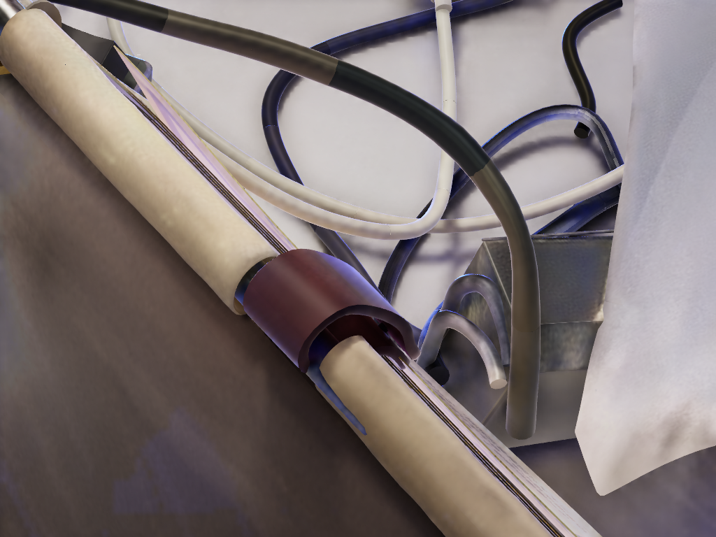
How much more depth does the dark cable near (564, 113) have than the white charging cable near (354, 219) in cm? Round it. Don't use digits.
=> seven centimetres
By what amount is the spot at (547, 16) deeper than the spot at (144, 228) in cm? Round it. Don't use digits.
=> twenty-one centimetres
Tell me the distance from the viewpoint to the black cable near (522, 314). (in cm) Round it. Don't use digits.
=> forty-three centimetres
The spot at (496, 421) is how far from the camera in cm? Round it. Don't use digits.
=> forty-seven centimetres
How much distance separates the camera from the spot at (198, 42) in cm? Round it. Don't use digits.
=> forty-one centimetres
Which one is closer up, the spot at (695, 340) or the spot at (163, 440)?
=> the spot at (163, 440)
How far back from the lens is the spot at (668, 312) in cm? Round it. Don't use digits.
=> forty-four centimetres
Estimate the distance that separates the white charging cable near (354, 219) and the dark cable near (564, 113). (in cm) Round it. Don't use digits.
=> ten centimetres
